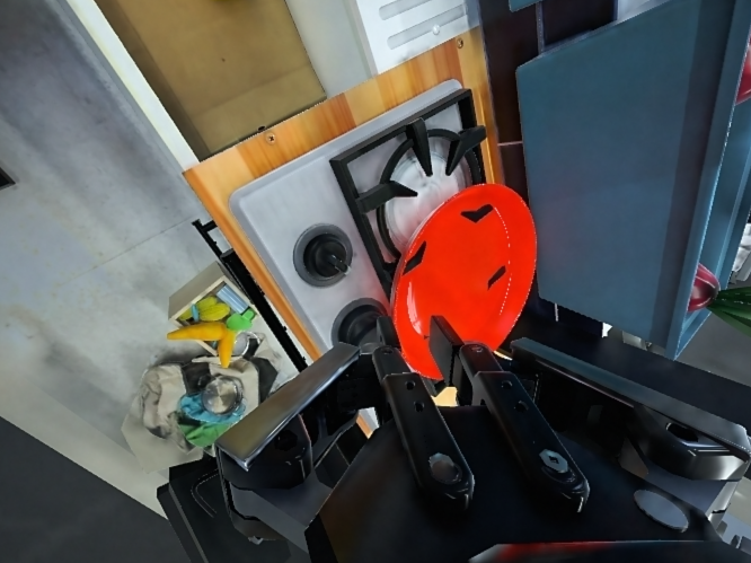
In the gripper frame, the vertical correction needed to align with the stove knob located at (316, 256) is 0.032 m up.
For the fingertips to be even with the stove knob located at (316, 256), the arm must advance 0.054 m.
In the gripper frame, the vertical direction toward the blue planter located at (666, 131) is up.
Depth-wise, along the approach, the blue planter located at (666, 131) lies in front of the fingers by 0.042 m.
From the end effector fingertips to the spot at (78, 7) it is 0.242 m.
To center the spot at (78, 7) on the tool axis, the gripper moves 0.173 m left and 0.166 m up.
